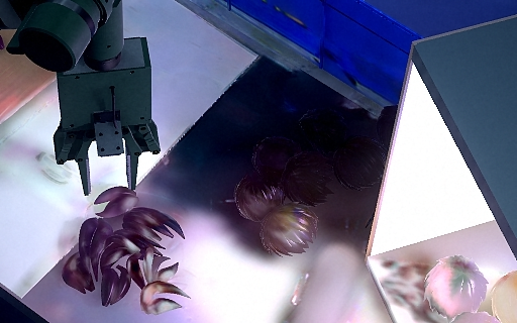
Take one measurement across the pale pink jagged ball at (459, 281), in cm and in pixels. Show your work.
Real size ≈ 6.7 cm
Opposite edges: (437, 312), (474, 261)
Apparent size = √((474 − 437)² + (312 − 261)²) = 63 px
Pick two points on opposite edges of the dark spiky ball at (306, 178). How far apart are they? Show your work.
Real size ≈ 5.7 cm
Opposite edges: (280, 178), (330, 178)
Apparent size = 330 − 280 = 50 px
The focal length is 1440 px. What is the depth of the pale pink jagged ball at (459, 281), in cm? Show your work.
Depth = focal length × real size ÷ apparent size = 1440 × 6.7 ÷ 63 = 153.1 cm
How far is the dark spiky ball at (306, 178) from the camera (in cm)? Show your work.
Depth = focal length × real size ÷ apparent size = 1440 × 5.7 ÷ 50 = 164.2 cm
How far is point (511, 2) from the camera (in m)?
1.83
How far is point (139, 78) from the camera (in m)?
1.42
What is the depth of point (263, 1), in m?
1.74
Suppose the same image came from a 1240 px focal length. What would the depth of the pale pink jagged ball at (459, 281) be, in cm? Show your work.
Depth = focal length × real size ÷ apparent size = 1240 × 6.7 ÷ 63 = 131.9 cm
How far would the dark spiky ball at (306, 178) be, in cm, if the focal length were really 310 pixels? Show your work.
Depth = focal length × real size ÷ apparent size = 310 × 5.7 ÷ 50 = 35.3 cm
